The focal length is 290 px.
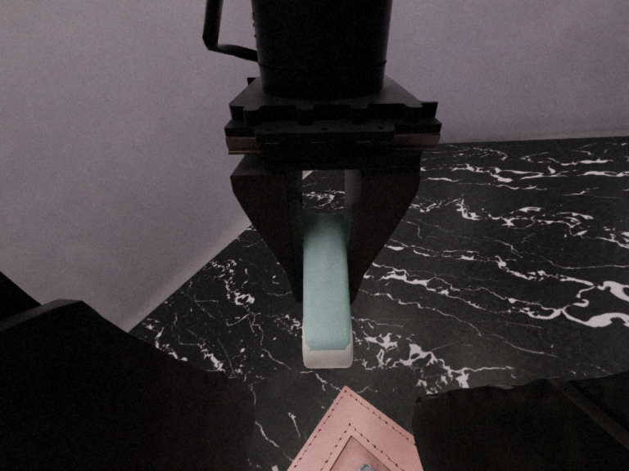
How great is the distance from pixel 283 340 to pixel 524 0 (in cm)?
62.2

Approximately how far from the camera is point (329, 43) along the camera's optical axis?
0.334 feet

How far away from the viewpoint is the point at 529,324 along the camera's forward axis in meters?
0.296

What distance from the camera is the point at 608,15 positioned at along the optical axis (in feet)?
1.308

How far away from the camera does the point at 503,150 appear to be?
21.72 inches

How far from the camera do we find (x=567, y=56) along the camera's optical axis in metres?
0.450

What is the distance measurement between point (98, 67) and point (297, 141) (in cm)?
54.4

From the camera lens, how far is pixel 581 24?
1.375 ft

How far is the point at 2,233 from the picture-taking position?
0.406m

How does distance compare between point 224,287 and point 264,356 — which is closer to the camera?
point 264,356

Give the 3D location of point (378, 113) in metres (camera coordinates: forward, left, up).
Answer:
(0.109, -0.025, 0.047)

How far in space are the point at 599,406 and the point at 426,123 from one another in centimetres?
9.5

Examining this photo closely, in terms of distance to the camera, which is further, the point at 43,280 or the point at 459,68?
the point at 459,68

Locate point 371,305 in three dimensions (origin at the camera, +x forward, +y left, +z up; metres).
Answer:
(0.383, -0.076, -0.094)

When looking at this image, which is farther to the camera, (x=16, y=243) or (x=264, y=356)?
(x=16, y=243)

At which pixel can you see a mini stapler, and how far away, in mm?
(326, 304), 121 mm

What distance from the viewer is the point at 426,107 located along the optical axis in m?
0.108

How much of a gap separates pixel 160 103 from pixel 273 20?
1.748 feet
